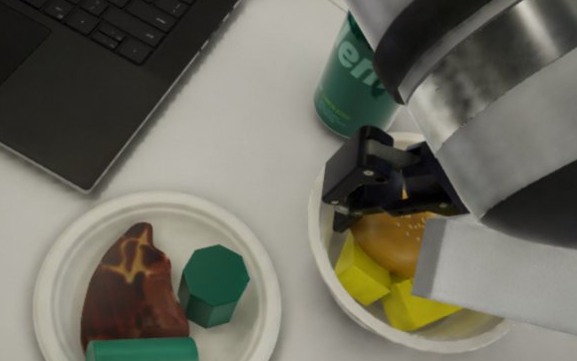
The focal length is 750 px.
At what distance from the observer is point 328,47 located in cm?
62.1

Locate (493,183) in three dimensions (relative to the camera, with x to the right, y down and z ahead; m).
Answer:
(0.060, 0.001, 0.219)

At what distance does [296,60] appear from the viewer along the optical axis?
0.61 m

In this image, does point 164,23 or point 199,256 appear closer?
point 199,256

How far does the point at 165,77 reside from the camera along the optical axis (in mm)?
553

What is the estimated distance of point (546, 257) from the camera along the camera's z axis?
13.07 inches

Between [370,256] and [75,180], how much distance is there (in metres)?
0.20

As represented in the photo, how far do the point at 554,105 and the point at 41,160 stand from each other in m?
0.38

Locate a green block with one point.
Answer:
(199, 290)

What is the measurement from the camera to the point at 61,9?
561 millimetres

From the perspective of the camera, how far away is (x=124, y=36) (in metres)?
0.56

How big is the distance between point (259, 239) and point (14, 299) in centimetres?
16.3

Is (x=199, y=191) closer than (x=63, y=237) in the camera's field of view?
No

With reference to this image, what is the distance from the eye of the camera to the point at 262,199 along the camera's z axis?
0.54m

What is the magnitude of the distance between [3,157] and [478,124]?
1.251 feet

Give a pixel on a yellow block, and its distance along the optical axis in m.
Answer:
(369, 276), 0.471 m

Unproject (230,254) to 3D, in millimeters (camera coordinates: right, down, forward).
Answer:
(-35, 45, 460)

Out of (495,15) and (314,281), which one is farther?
(314,281)

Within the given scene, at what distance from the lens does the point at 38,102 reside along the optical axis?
518 mm
